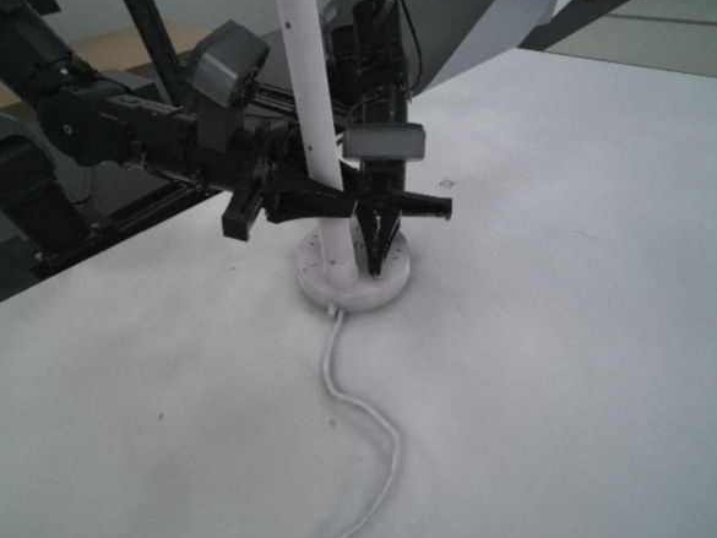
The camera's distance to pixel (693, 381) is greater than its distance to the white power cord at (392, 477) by 0.069 metres.
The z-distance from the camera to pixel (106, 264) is 0.487 metres.
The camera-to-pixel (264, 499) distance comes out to 0.272 metres.
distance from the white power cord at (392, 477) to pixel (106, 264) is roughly 0.489 metres
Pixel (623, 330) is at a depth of 0.353 metres.
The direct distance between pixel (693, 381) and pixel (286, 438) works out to 0.376 metres.
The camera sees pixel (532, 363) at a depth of 0.336 metres.
